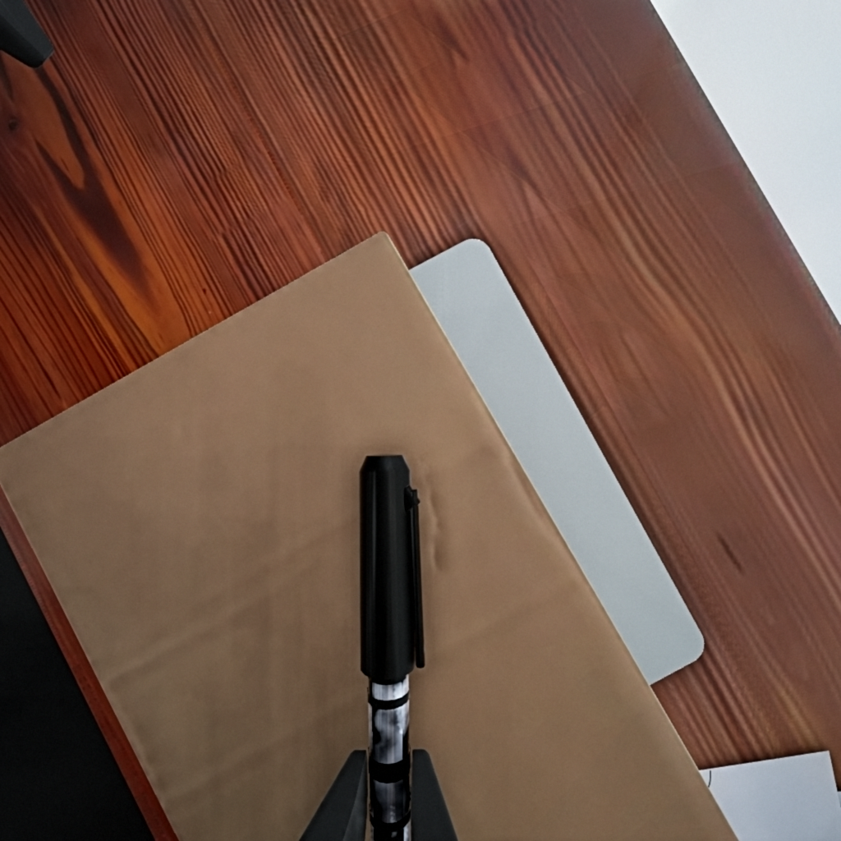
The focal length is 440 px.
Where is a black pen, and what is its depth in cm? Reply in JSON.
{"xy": [388, 521], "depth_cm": 9.3}
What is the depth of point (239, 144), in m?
0.270
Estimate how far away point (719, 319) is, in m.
0.263
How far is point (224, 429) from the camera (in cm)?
13.0
